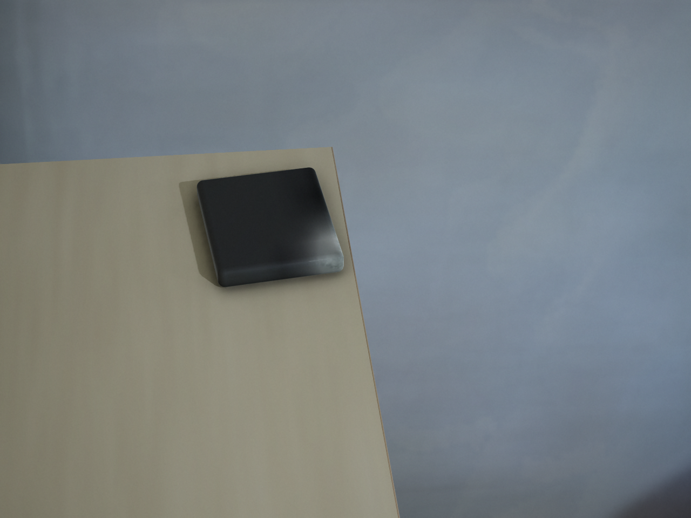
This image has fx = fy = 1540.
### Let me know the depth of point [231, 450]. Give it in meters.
0.94 m

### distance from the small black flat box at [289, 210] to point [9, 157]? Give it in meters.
0.56 m

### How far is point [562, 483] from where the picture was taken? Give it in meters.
2.01 m

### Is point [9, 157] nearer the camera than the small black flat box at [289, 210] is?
No

